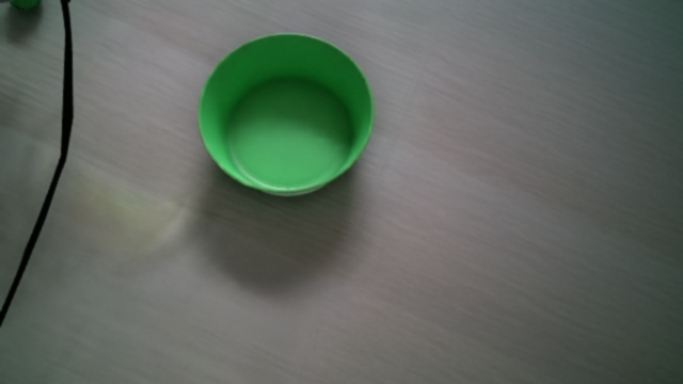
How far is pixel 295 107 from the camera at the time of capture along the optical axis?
68.8cm

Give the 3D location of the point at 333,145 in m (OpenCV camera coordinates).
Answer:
(-0.005, -0.032, 0.677)

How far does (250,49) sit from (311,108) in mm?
59

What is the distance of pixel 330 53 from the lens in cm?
66.7

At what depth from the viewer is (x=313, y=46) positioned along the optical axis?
26.32 inches

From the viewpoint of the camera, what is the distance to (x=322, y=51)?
0.67 m

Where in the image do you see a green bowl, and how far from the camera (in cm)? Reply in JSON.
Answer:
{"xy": [320, 114], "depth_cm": 68.6}

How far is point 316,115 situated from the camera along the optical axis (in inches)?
26.98

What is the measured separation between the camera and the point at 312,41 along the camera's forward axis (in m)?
0.67

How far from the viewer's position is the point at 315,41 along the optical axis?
0.66m

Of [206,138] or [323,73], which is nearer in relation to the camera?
[206,138]

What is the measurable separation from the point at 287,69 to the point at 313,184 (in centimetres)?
8.4

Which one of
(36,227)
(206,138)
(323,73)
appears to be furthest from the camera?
(323,73)

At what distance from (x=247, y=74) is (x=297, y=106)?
41mm

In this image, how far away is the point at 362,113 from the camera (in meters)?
0.66

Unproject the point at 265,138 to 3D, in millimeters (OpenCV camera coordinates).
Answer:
(-52, -37, 679)

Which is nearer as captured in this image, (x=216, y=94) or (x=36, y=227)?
(x=36, y=227)

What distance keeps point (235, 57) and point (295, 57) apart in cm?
4.2
